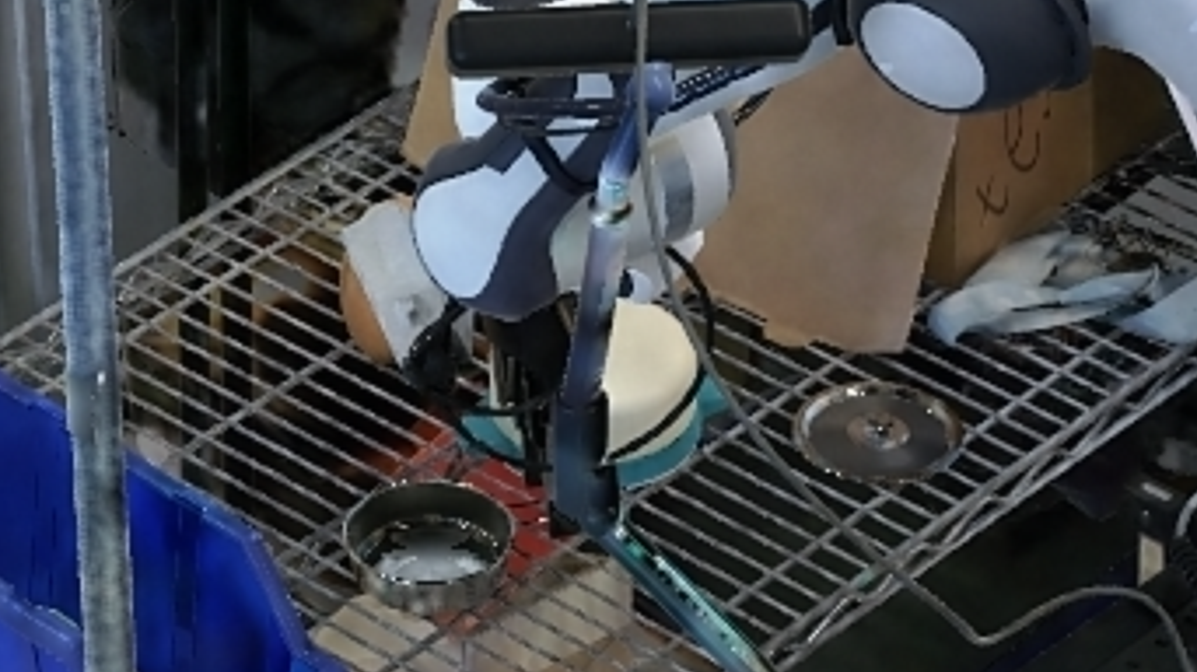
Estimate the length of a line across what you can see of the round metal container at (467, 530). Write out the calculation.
Real size ≈ 9.3 cm
Opposite edges: (347, 547), (510, 547)
Size in the image = 510 - 347 = 163 px
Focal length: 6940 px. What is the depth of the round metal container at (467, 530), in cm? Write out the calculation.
Depth = focal length · real size / size in the image = 6940 · 9.3 / 163 = 396.0 cm
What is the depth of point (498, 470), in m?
4.301
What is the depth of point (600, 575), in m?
4.357
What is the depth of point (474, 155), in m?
3.645
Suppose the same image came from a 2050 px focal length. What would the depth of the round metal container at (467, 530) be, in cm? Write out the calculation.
Depth = focal length · real size / size in the image = 2050 · 9.3 / 163 = 117.0 cm
